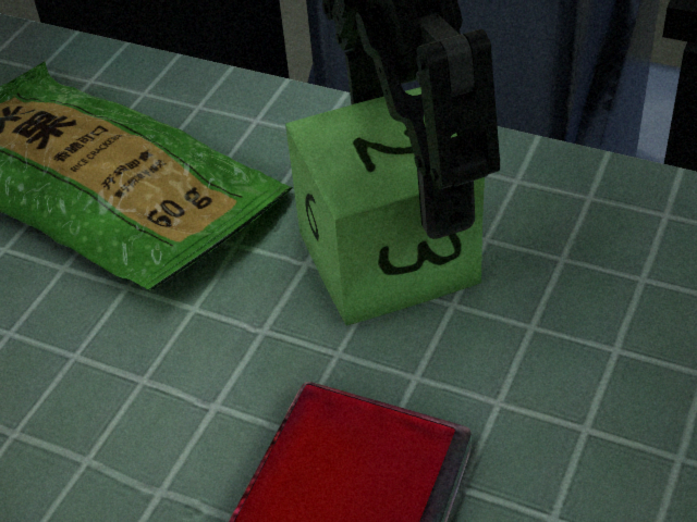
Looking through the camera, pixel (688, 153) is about 715 millimetres away.
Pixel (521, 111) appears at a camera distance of 802 millimetres.
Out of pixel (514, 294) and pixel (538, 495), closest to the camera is pixel (538, 495).
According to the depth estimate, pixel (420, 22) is 416 millimetres from the camera.
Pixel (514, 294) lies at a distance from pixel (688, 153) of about 242 millimetres.
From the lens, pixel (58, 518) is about 464 millimetres away.
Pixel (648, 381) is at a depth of 493 millimetres.
